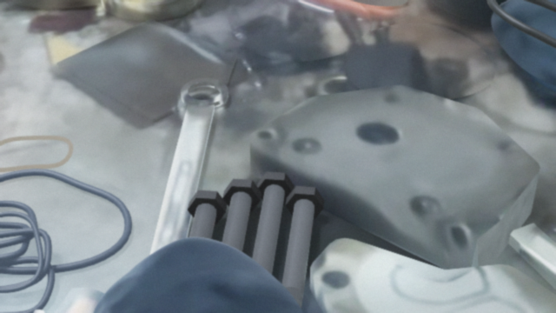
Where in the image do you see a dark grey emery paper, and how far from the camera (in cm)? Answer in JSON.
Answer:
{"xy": [152, 90], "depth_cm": 57.4}

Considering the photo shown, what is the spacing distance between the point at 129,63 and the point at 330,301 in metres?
0.240

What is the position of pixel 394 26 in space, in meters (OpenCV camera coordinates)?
(0.075, -0.083, 0.637)

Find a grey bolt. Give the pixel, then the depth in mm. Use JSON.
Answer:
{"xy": [300, 204], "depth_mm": 472}

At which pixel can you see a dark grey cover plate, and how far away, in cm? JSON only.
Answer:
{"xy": [400, 146], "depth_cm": 49.1}

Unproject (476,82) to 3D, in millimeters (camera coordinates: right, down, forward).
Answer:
(116, -43, 583)

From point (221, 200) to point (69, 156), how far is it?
3.80 inches

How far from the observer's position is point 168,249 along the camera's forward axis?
419mm

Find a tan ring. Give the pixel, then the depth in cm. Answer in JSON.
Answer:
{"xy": [49, 167], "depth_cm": 51.5}

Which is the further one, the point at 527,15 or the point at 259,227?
the point at 527,15

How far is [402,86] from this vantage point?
0.542 metres

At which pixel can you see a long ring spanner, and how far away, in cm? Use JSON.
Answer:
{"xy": [195, 133], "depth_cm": 53.3}

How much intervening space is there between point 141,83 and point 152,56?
0.031 metres

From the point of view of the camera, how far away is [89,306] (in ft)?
1.351

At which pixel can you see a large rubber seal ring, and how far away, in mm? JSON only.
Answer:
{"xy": [526, 29], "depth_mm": 446}

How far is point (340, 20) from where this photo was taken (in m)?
0.644

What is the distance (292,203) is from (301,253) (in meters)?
0.037

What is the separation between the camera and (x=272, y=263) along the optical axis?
0.446 metres

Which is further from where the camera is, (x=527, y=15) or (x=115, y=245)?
(x=527, y=15)

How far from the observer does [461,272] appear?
0.434 m

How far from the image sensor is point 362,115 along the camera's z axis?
1.692 feet

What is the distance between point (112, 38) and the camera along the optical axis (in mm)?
624
